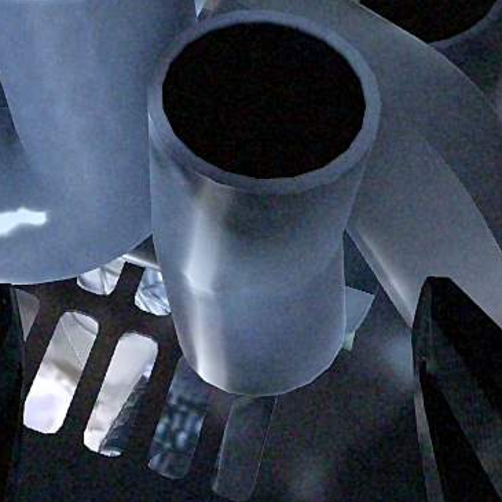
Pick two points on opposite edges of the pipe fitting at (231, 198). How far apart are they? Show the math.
Actual size ~ 4.0 cm
Edge pixels: (149, 185), (348, 217)
Apparent size = sqrt((348 - 149)**2 + (217 - 185)**2) = 202 px
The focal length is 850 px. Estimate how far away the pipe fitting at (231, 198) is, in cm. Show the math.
Distance = focal length * actual size / apparent size = 850 * 4.0 / 202 = 16.8 cm
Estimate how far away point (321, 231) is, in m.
0.17
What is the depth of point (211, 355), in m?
0.20
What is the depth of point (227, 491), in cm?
86.7
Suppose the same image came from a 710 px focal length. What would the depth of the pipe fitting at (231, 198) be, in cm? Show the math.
Distance = focal length * actual size / apparent size = 710 * 4.0 / 202 = 14.1 cm
